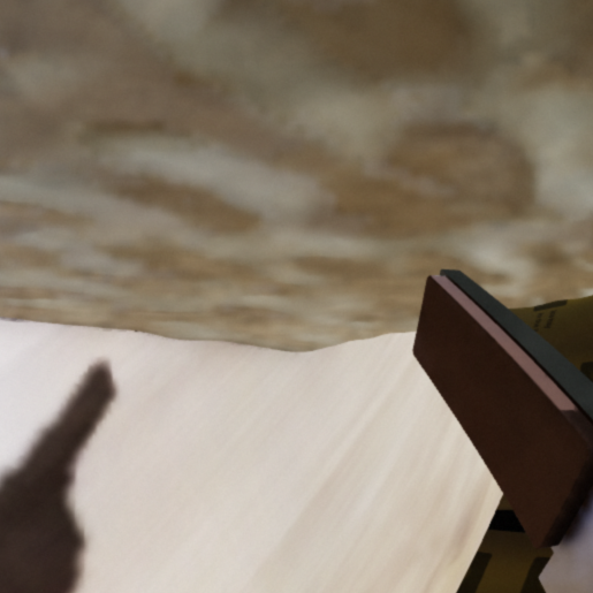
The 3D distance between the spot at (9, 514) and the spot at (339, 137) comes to 163 millimetres.
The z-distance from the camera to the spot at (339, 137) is 73 millimetres.
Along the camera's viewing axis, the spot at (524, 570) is 464 millimetres out.
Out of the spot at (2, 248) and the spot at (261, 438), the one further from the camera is the spot at (261, 438).
